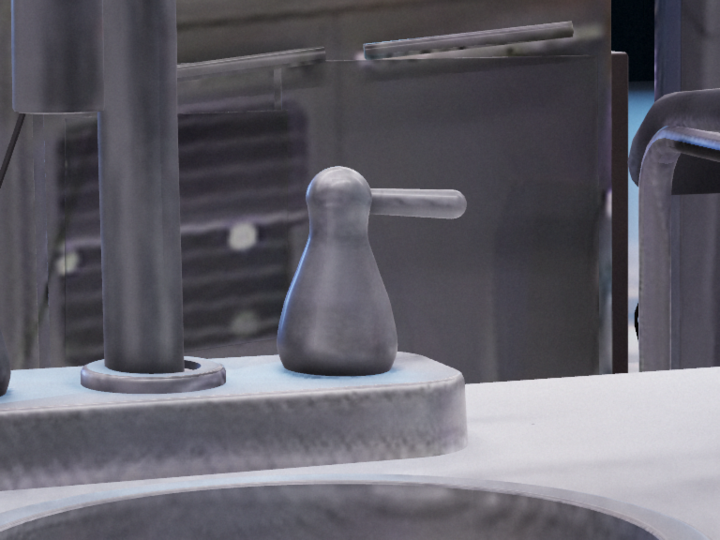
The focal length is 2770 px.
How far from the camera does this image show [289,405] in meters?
0.657

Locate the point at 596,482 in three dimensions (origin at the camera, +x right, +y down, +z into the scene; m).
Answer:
(0.054, 0.049, 0.637)

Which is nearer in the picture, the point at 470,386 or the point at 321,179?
the point at 321,179

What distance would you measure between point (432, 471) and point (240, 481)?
0.155 feet

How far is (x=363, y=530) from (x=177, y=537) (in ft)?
0.141

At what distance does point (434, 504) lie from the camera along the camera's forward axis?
2.072 feet

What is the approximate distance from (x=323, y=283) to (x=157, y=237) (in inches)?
1.75

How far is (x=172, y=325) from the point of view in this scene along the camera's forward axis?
2.184 ft

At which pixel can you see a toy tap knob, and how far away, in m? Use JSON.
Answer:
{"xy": [340, 283], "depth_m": 0.677}

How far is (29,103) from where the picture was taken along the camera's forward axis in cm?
57.5

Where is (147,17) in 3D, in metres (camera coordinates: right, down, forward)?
(-0.050, -0.060, 0.654)

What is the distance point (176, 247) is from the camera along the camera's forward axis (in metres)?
0.666

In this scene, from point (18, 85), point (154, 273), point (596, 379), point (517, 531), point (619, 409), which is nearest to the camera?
point (18, 85)

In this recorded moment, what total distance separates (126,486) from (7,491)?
0.089ft

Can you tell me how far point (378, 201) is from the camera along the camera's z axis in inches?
26.93

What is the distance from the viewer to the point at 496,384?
0.775 m

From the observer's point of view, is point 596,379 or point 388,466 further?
point 596,379

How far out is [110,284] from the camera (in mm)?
664
